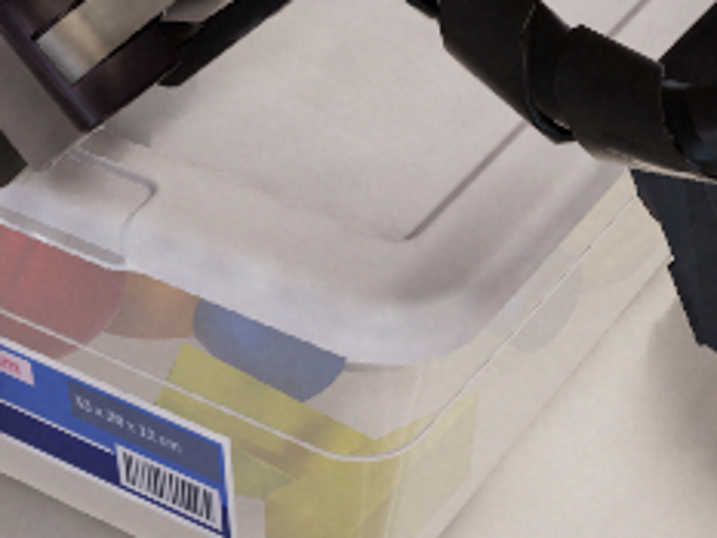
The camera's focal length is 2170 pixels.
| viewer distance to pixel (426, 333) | 16.7 inches |
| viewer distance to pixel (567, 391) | 23.4 inches |
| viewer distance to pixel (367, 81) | 19.3 inches |
